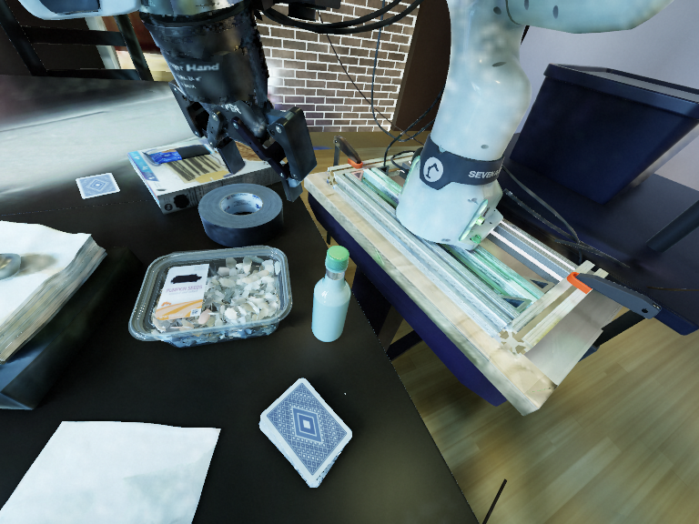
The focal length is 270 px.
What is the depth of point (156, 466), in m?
0.272
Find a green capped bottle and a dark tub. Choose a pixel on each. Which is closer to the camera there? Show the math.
Green capped bottle: at (329, 308), depth ≈ 32.8 cm
Dark tub: at (563, 132), depth ≈ 68.5 cm
Comparison: 32.8 < 68.5
Closer: green capped bottle
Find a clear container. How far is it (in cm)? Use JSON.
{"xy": [162, 308], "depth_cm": 32.5}
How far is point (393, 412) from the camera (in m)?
0.340
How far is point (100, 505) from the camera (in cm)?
24.8
